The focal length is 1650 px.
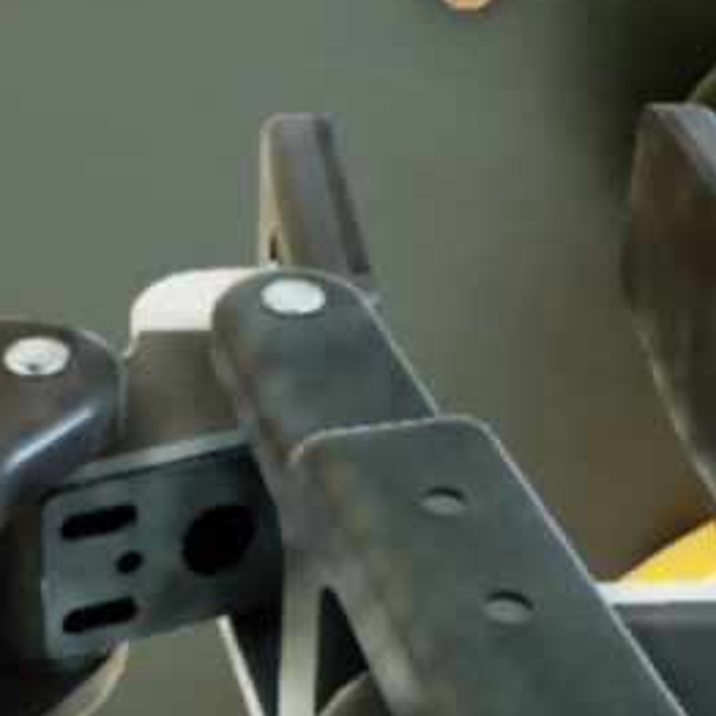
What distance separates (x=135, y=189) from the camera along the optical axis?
381 millimetres

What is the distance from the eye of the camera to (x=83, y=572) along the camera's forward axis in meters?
0.115

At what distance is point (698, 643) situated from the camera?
0.096 meters

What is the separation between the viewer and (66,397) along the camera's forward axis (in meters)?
0.109

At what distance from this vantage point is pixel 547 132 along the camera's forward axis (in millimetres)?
378

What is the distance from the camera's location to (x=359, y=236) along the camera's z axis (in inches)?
5.36

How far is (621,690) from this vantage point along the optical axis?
0.269 feet

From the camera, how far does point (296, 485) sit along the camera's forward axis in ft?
0.330

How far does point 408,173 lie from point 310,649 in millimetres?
287

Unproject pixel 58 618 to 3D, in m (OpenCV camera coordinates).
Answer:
(-0.021, 0.018, 0.116)

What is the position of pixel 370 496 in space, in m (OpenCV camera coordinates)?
(0.001, 0.008, 0.094)

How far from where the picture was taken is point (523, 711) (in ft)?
0.263

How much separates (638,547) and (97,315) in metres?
0.164

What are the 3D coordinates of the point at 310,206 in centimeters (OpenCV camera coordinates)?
(-0.4, -1.3, 14.1)
